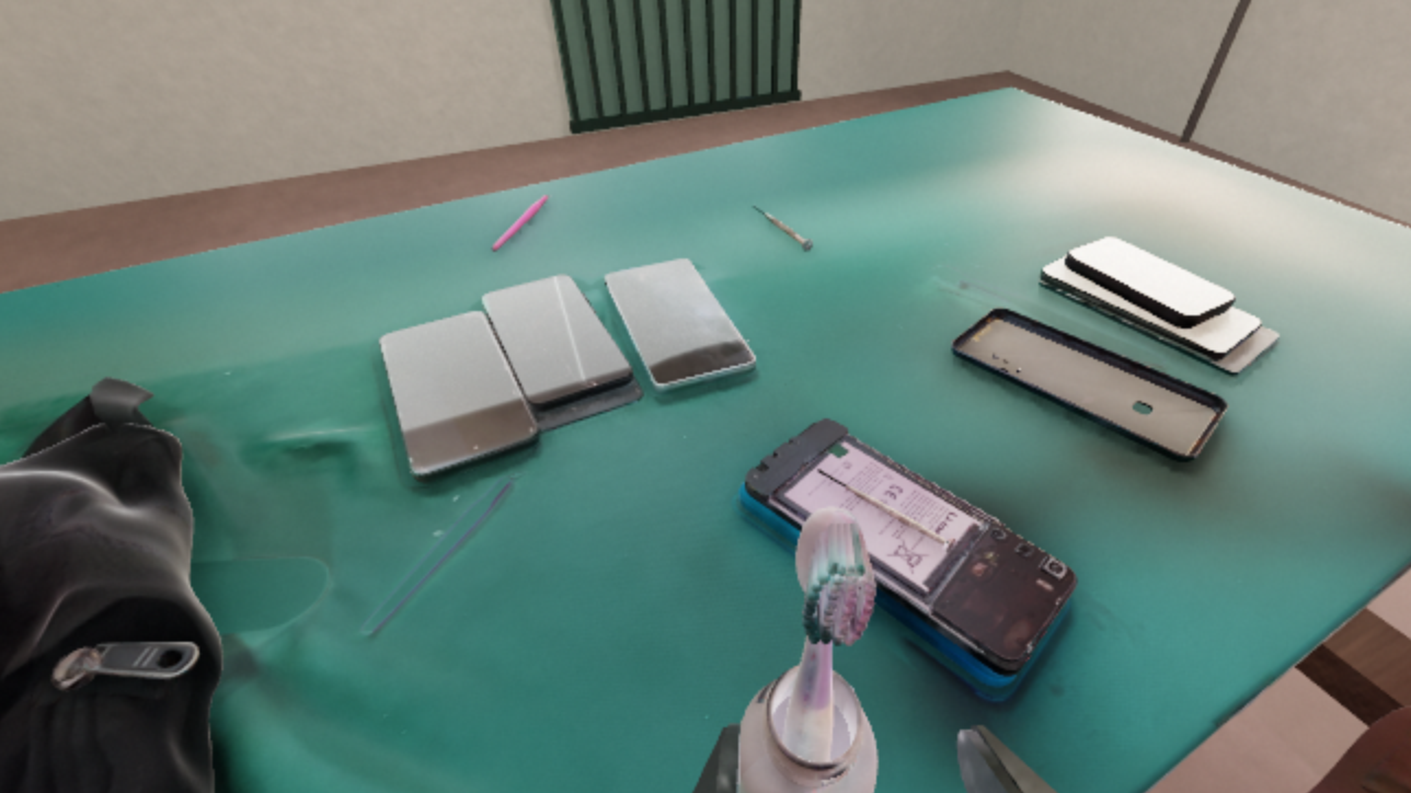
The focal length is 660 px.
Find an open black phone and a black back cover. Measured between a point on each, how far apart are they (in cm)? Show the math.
Open black phone: at (982, 601), depth ≈ 31.3 cm
Black back cover: at (1081, 386), depth ≈ 46.3 cm
Offset in the image plane ≈ 16.2 cm
Depth offset = 46.3 - 31.3 = 15.0 cm
Straight-line distance = √(offset in the image plane² + depth offset²) = √(16.2² + 15.0²) = 22.1 cm
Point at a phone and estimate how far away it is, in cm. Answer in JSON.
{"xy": [459, 366], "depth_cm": 46.1}
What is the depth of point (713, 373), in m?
0.458
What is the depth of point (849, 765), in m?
0.177
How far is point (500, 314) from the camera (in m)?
0.510
